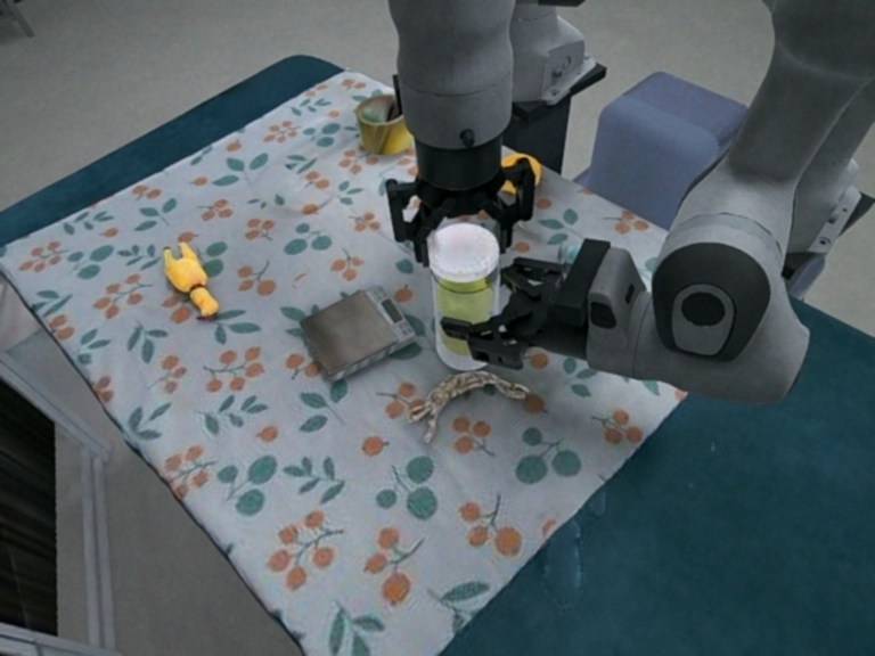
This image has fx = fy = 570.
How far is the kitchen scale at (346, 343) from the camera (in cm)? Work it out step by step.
Real size ≈ 12.4 cm
Edge pixels: (314, 352), (399, 309)
Size in the image = sqrt((399 - 314)^2 + (352 - 309)^2) = 95 px
Depth = focal length * real size / size in the image = 570 * 12.4 / 95 = 74.4 cm
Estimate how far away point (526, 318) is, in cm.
60.1
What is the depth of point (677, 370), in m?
0.518
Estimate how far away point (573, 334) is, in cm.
56.4
